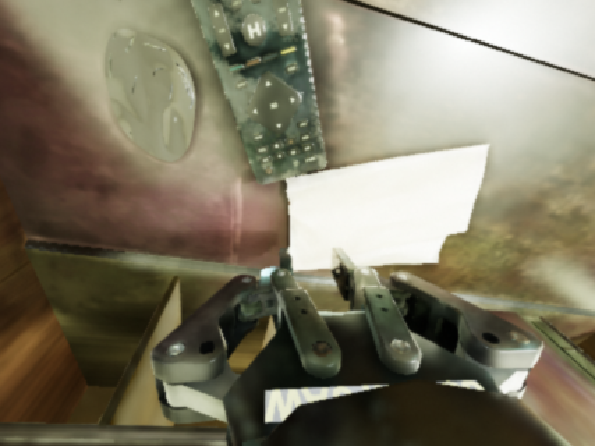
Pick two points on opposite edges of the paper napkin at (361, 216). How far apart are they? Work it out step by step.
Actual span ~ 17.5 cm
Edge pixels: (289, 227), (475, 201)
Apparent span = sqrt((475 - 289)**2 + (227 - 201)**2) = 188 px
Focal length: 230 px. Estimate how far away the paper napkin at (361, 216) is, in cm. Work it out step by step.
Depth = focal length * actual span / apparent span = 230 * 17.5 / 188 = 21.4 cm
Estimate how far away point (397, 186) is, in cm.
20.1
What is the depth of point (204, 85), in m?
0.160
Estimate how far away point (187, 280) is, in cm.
24.5
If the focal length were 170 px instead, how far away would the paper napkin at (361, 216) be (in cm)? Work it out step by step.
Depth = focal length * actual span / apparent span = 170 * 17.5 / 188 = 15.8 cm
